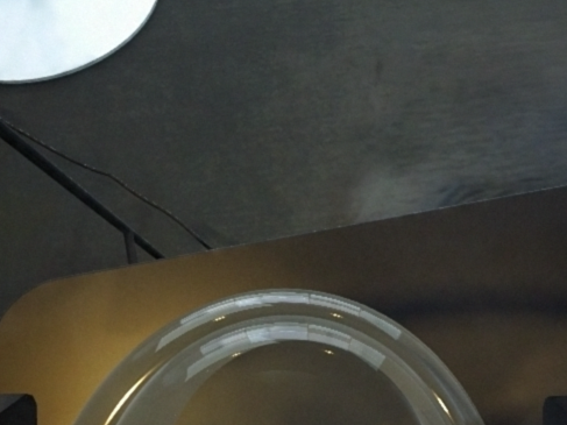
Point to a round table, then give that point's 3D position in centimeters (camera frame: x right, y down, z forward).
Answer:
[70,1], at (-51.9, -52.2, 126.5)

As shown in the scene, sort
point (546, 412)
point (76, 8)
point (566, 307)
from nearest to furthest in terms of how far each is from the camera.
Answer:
point (546, 412), point (566, 307), point (76, 8)

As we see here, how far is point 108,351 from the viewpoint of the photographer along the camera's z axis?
5.91 inches

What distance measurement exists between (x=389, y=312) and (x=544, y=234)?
0.057 meters

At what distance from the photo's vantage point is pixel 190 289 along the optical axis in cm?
15.6

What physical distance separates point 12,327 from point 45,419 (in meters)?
0.029

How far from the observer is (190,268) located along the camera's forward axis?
6.26 inches

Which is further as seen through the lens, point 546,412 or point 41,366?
point 41,366

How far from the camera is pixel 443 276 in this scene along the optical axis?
15.2cm

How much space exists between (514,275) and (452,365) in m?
0.035

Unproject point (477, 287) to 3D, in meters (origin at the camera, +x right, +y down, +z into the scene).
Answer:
(0.060, 0.023, 0.150)

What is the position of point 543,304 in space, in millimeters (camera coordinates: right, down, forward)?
(79, 28, 146)

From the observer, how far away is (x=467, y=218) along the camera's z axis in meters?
0.159

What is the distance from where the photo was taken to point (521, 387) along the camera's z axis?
5.42 inches

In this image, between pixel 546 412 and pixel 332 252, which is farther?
pixel 332 252

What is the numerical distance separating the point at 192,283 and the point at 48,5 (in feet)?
4.407

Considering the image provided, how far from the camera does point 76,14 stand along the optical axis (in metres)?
1.246

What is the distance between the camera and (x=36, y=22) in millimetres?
1241
